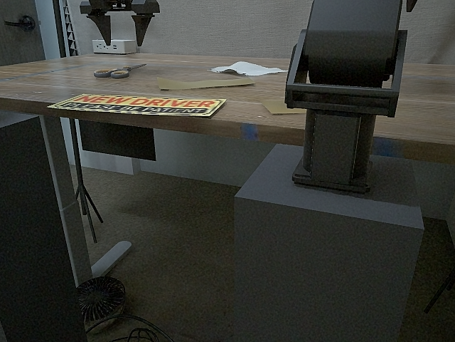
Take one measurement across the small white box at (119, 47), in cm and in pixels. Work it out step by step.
Real size ≈ 15.3 cm
Opposite edges: (93, 47), (135, 47)
Size in pixels = 135 - 93 = 42 px
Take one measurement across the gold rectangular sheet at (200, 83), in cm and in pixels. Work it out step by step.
Real size ≈ 18.7 cm
Opposite edges: (157, 83), (251, 84)
Size in pixels = sqrt((251 - 157)^2 + (84 - 83)^2) = 94 px
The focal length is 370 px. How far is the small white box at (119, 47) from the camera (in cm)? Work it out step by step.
Distance from the camera = focal length * real size / size in pixels = 370 * 15.3 / 42 = 134.8 cm
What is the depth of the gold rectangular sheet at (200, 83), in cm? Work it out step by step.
Distance from the camera = focal length * real size / size in pixels = 370 * 18.7 / 94 = 73.6 cm
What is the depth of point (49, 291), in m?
0.609
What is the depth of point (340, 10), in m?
0.291
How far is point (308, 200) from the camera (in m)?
0.292
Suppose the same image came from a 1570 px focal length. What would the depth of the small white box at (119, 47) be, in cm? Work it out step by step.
Distance from the camera = focal length * real size / size in pixels = 1570 * 15.3 / 42 = 571.9 cm
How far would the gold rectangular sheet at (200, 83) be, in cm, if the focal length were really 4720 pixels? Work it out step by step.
Distance from the camera = focal length * real size / size in pixels = 4720 * 18.7 / 94 = 939.0 cm
